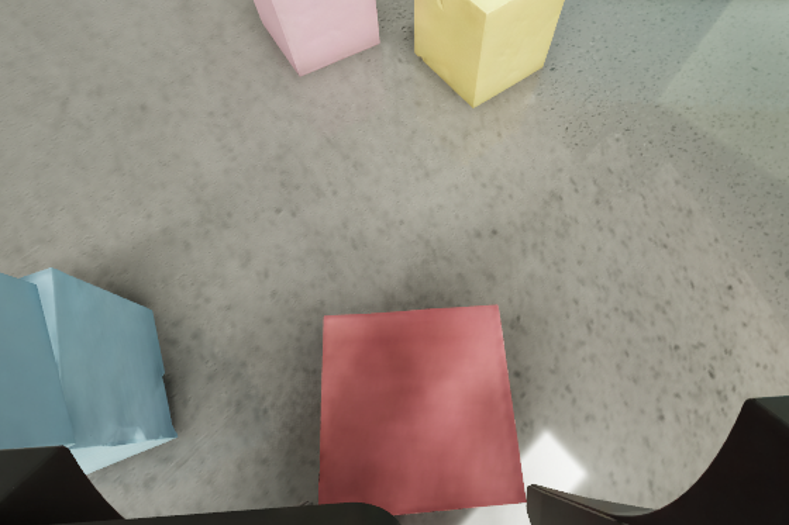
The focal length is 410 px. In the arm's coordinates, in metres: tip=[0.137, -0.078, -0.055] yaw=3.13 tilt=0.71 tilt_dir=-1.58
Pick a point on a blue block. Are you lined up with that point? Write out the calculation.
Blue block: pixel (124, 415)
Where the gripper would land if lowered vertically: (420, 490)
Gap right in the picture: about -0.107 m
Gap up in the picture: about 0.035 m
Picture right, in the arm's axes = (cos(yaw), sin(yaw)) = (cos(3.13), sin(3.13)) = (-1.000, 0.012)
Picture up, in the arm's axes = (-sin(yaw), cos(yaw)) = (-0.012, -1.000)
Move = gap right * picture right + gap up * picture up = -0.107 * (-1.000, 0.012) + 0.035 * (-0.012, -1.000) = (0.107, -0.036) m
New position = tip + move = (0.137, -0.078) + (0.107, -0.036) = (0.244, -0.114) m
Length of the move = sqrt(0.107^2 + (-0.036)^2) = 0.113 m
Lined up (within 0.02 m)? 0.113 >= 0.02, so no
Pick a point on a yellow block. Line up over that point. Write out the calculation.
Yellow block: pixel (495, 19)
Where the gripper would land if lowered vertically: (420, 490)
Gap right in the picture: about 0.048 m
Gap up in the picture: about 0.205 m
Picture right, in the arm's axes = (cos(yaw), sin(yaw)) = (cos(3.13), sin(3.13)) = (-1.000, 0.012)
Picture up, in the arm's axes = (-sin(yaw), cos(yaw)) = (-0.012, -1.000)
Move = gap right * picture right + gap up * picture up = 0.048 * (-1.000, 0.012) + 0.205 * (-0.012, -1.000) = (-0.050, -0.204) m
New position = tip + move = (0.137, -0.078) + (-0.050, -0.204) = (0.087, -0.282) m
Length of the move = sqrt((-0.050)^2 + (-0.204)^2) = 0.210 m
Lined up to begin with (within 0.02 m)? 0.210 >= 0.02, so no
